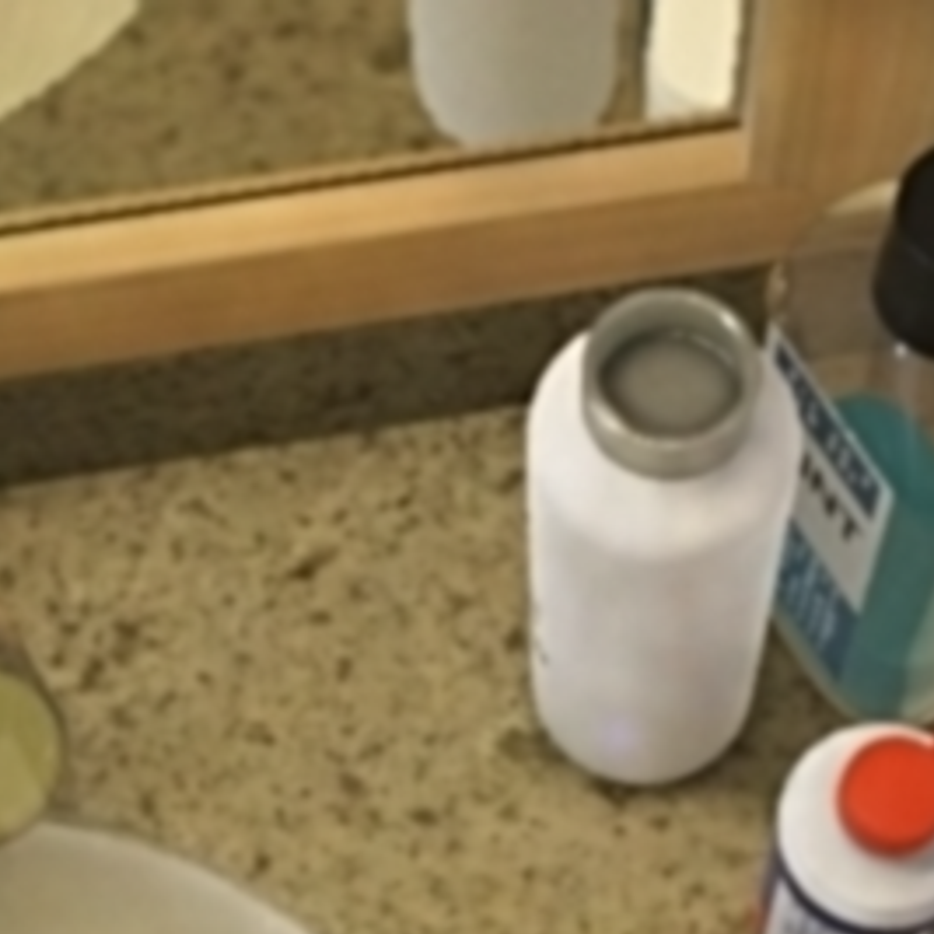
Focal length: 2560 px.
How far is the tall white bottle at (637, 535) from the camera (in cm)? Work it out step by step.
Actual span ≈ 7.4 cm
Edge pixels: (531, 535), (782, 535)
Apparent span = 782 − 531 = 251 px
Depth = focal length × actual span / apparent span = 2560 × 7.4 / 251 = 75.5 cm
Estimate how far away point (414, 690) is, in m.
0.912
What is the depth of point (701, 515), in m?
0.704
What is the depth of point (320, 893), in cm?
88.5
